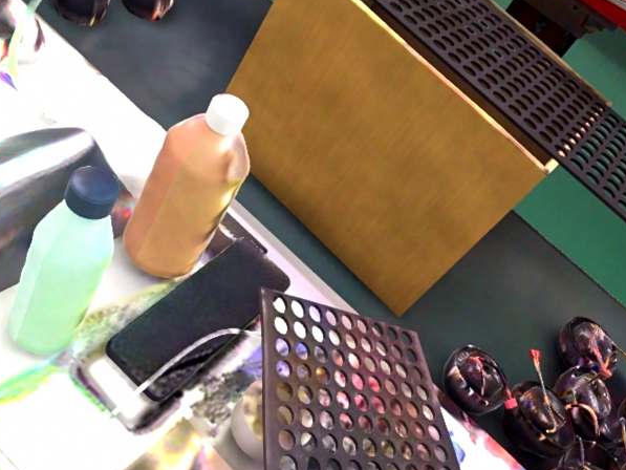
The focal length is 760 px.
Could you work out the distance between pixel x=365, y=355 and the small orange drink bottle at x=171, y=237?
A: 8 inches
B: 14 inches
C: 2 inches
D: 4 inches

A

What's the distance from my viewpoint to the small orange drink bottle at x=171, y=237?
A: 16 inches
B: 23 inches
C: 34 inches

B

Need to know if pixel x=87, y=346 is further from the camera than pixel x=91, y=26.
A: Yes
B: No

B

Tell me the distance from the viewpoint to pixel x=397, y=172.
A: 29 inches
B: 58 inches

A

Distance of pixel x=339, y=83 from the lens?
A: 29 inches
B: 20 inches

A

Is the separation between pixel x=302, y=214 and the camera under 20 inches?
A: No
B: Yes

A

Estimate how far from the lens pixel x=154, y=444 is.
A: 21 inches
B: 40 inches
C: 74 inches
D: 138 inches

A

